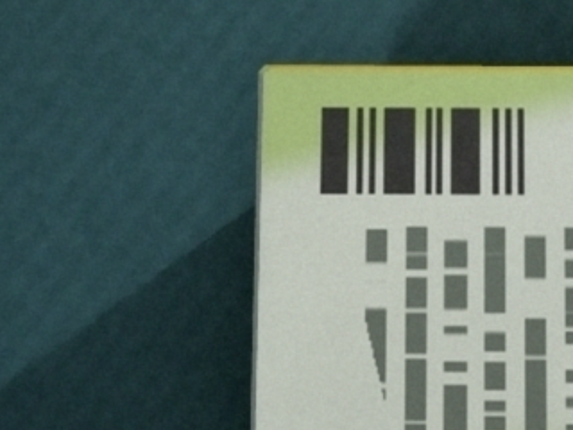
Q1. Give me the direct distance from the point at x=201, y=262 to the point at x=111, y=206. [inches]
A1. 0.5 in

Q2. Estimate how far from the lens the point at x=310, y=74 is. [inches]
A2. 6.1 in

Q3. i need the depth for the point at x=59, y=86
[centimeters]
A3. 20.2 cm

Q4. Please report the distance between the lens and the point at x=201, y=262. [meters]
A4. 0.197 m

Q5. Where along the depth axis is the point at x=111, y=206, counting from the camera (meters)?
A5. 0.199 m

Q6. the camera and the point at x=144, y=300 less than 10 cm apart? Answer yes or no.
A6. no

